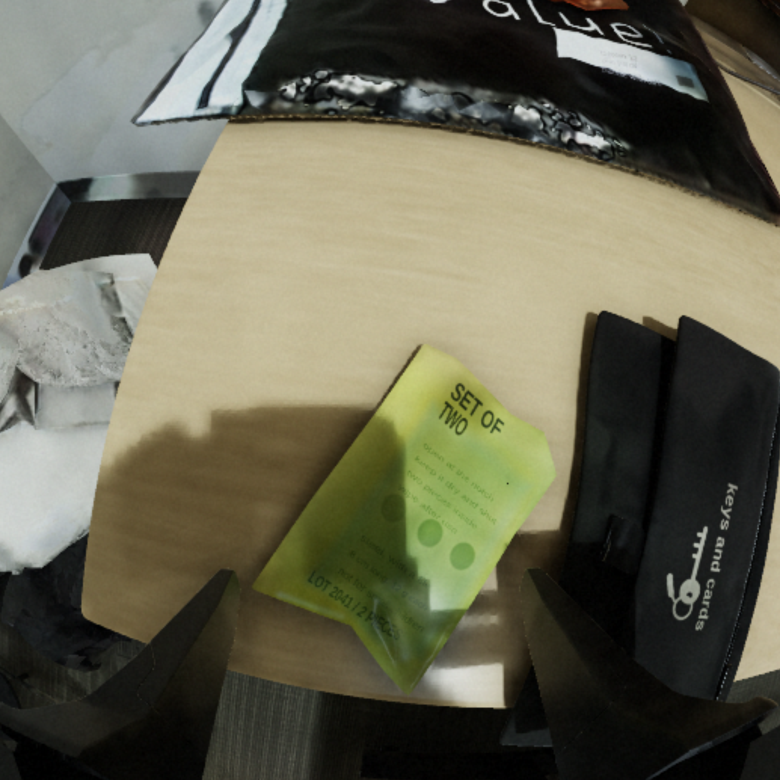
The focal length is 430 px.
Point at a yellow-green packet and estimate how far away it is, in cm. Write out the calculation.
Location: (439, 475)
Edge pixels: (339, 462), (493, 568)
Apparent span = sqrt((493 - 339)^2 + (568 - 462)^2) = 187 px
Physical span ≈ 5.9 cm
Depth = focal length * physical span / apparent span = 430 * 5.9 / 187 = 13.6 cm
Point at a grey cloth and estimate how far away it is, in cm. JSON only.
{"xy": [27, 338], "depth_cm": 49.6}
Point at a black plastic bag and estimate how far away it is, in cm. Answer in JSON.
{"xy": [331, 47], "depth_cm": 16.3}
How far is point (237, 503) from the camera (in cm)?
13.5
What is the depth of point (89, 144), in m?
0.815
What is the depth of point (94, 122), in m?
0.741
